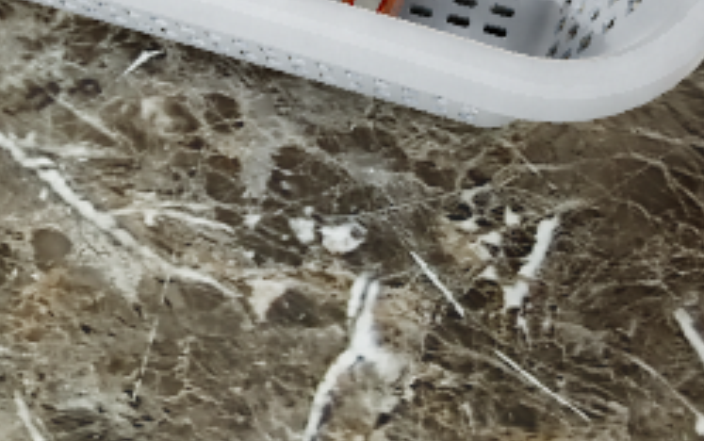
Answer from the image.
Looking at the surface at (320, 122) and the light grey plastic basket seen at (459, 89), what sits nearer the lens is the light grey plastic basket seen at (459, 89).
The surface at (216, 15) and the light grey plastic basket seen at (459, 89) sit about 6.6 cm from each other.
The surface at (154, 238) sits 30.0 cm from the camera.
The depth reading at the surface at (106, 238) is 30.0 cm.
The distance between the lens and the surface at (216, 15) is 21.3 cm.
